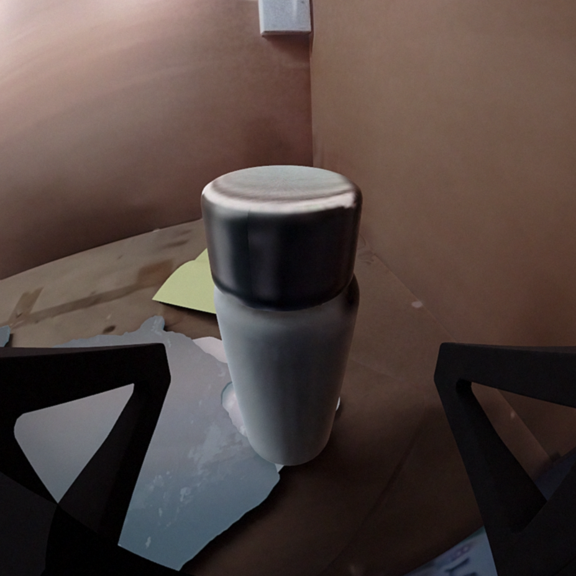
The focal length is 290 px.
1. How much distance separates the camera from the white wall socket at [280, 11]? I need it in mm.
approximately 336 mm
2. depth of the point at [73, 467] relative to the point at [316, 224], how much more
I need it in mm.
approximately 91 mm
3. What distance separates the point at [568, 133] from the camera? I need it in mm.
approximately 105 mm
